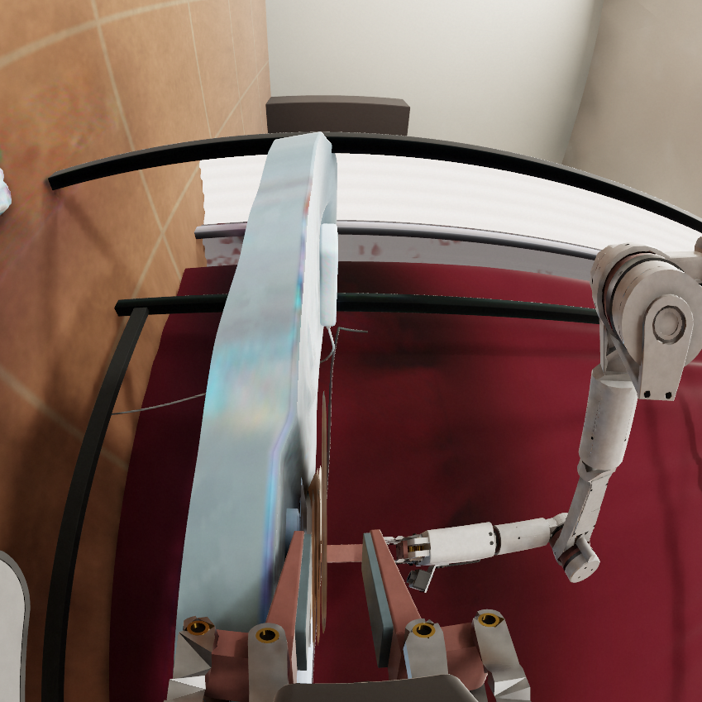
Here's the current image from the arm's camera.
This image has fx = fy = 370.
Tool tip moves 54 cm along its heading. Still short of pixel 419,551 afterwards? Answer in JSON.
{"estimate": false}
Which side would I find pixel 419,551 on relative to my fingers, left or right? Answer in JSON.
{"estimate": "right"}
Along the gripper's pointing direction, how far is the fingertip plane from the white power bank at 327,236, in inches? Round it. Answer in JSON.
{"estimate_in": 14}
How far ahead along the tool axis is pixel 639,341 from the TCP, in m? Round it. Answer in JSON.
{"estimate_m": 0.03}
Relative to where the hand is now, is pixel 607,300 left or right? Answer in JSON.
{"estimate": "right"}
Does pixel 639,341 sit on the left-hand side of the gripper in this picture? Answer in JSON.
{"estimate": false}
